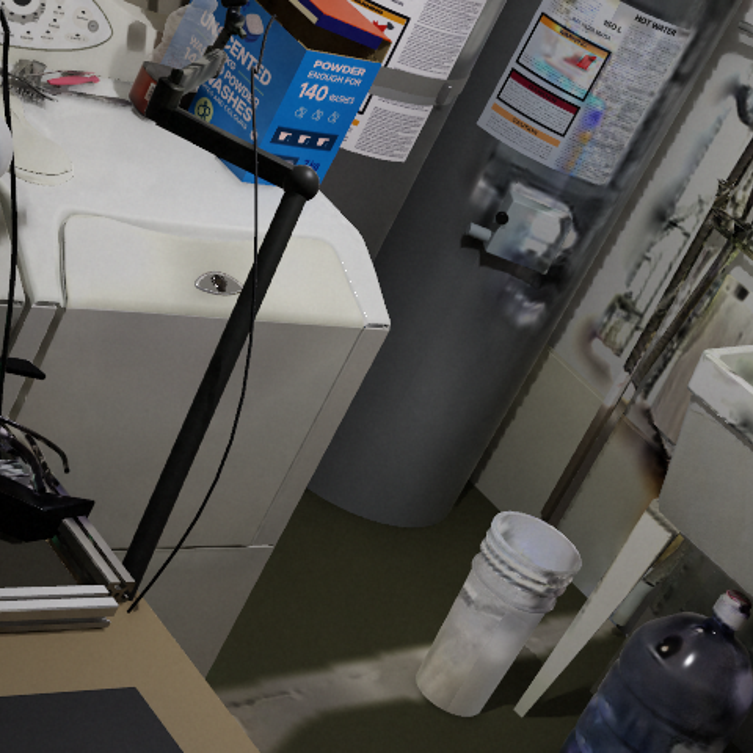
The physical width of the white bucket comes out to 0.5 feet.
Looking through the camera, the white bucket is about 14.2 feet away.
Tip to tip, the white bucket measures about 1.3 feet.
